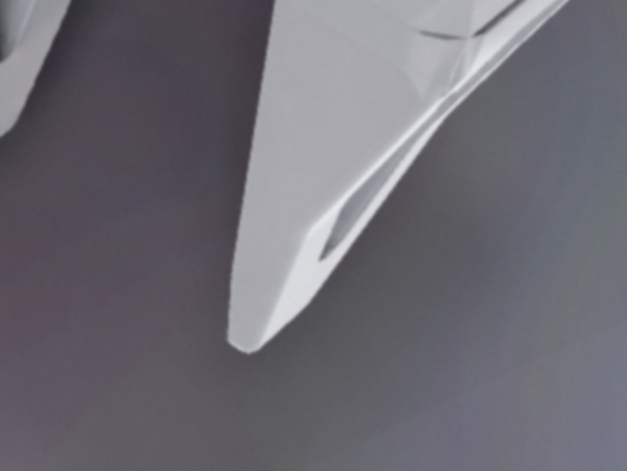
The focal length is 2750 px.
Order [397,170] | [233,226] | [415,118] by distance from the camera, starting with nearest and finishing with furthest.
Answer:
[415,118] → [397,170] → [233,226]

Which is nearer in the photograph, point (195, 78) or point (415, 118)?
point (415, 118)

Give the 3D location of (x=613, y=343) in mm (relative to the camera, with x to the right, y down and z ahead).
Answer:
(41, 15, 376)

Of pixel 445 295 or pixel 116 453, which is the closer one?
pixel 116 453

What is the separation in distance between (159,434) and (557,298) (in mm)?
61

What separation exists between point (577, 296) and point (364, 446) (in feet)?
0.135

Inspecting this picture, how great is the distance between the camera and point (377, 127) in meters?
0.284

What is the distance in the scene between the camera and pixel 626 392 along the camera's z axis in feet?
1.222

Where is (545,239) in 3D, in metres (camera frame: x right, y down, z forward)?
(0.032, 0.000, 0.383)

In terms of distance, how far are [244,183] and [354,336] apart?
0.088 feet

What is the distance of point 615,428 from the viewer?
0.369 meters

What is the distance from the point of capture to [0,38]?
1.149 ft

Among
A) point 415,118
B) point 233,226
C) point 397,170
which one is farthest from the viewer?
point 233,226

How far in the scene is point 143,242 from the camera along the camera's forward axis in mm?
367

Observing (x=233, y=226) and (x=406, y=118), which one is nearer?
(x=406, y=118)

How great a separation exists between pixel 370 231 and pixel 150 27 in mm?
44

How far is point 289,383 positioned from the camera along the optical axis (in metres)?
0.360

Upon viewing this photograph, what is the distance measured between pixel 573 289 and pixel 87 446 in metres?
0.074

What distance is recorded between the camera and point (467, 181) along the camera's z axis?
384mm

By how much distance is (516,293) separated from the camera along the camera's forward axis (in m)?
0.376

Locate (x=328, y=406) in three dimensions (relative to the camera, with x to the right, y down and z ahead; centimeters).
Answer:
(0.2, 2.2, 35.9)

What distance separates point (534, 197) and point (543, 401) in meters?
0.033

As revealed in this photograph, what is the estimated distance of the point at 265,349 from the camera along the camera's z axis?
14.24 inches
